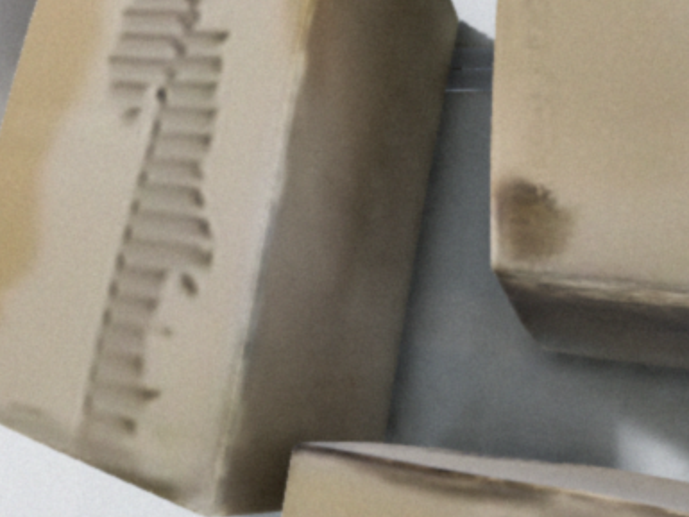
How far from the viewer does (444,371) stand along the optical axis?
320 mm

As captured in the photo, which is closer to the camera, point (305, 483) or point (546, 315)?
point (305, 483)

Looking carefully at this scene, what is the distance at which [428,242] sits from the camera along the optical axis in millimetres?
333

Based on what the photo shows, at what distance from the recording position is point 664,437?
0.290 meters

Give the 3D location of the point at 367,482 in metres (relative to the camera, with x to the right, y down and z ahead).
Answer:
(0.005, 0.048, 0.183)

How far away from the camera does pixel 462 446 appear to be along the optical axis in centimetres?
31.2

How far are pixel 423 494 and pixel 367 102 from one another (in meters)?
0.132

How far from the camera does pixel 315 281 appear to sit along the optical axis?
0.236 meters

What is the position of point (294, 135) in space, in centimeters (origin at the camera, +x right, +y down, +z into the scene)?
(-1.3, -3.3, 21.8)

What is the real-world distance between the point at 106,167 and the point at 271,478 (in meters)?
0.097

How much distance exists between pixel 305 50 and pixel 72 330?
0.098 meters

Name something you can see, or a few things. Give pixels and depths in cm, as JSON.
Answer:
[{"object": "brown box", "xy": [140, 170], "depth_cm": 22.5}]

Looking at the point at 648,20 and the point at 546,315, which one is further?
the point at 546,315

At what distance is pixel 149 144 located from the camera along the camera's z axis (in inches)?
8.91

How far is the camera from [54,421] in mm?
217

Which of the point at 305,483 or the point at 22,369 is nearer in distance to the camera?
the point at 305,483

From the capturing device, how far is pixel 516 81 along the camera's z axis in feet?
0.711

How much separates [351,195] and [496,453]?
116 millimetres
